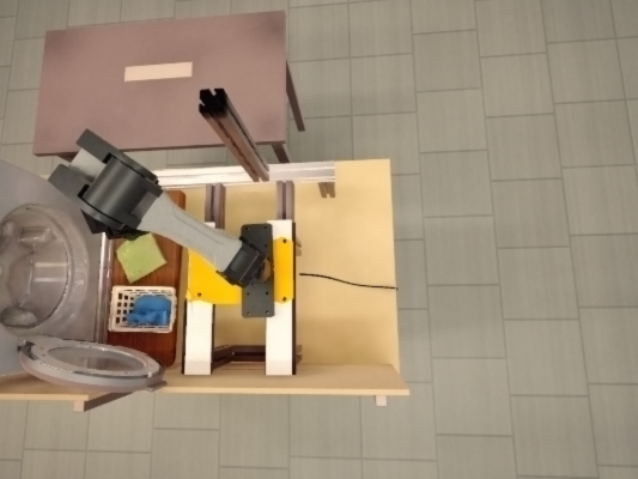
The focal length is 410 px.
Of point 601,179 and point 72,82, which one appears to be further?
point 601,179

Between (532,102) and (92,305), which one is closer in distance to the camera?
(92,305)

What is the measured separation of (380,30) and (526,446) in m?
1.97

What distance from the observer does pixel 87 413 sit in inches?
71.26

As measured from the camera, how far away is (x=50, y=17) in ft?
7.18

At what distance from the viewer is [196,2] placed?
83.69 inches

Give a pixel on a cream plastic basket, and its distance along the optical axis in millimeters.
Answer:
(172, 315), 913 millimeters

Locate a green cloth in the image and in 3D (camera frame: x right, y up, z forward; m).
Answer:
(145,256), at (-0.432, -0.043, 0.996)

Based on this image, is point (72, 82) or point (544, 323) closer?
point (72, 82)

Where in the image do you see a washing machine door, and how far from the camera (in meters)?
(113, 376), 0.669 meters

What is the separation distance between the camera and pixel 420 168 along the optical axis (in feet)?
6.16

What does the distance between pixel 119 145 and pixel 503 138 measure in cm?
159.6

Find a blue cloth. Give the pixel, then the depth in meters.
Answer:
(144,315), 0.926 meters

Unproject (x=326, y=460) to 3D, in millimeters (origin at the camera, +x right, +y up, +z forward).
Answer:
(29, -924, 1698)

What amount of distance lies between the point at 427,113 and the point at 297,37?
76.1 centimetres

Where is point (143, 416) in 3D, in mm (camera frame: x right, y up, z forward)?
(-786, -787, 1789)

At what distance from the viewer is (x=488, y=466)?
164.6cm

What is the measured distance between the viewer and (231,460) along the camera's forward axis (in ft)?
5.67

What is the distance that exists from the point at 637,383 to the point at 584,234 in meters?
0.62

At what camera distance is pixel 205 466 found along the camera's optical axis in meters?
1.73

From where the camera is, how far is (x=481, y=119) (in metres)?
1.89
